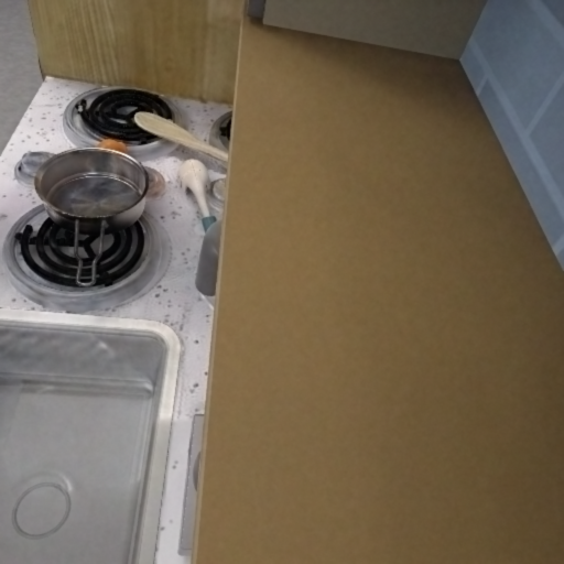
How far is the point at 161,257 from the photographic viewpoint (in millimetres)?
468

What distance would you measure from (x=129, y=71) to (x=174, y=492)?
1.644 feet

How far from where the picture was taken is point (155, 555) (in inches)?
12.36

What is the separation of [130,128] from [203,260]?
0.354 m

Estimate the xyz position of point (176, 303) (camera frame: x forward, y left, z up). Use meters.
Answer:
(0.438, 0.092, -0.019)

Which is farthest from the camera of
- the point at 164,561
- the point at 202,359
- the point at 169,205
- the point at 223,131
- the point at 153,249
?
the point at 223,131

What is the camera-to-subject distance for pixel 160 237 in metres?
0.484

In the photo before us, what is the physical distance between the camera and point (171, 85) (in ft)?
2.062

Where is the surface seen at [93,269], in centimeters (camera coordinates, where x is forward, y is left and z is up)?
(39.6, 15.0, 1.0)

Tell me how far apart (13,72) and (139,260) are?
1.558 metres

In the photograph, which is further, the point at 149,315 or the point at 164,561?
the point at 149,315

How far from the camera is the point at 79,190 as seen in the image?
0.477 m

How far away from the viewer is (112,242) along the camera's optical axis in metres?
0.458

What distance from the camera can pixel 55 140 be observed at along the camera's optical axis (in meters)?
0.546

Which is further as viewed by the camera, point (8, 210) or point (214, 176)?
point (214, 176)

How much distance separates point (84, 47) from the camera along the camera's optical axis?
0.591 metres
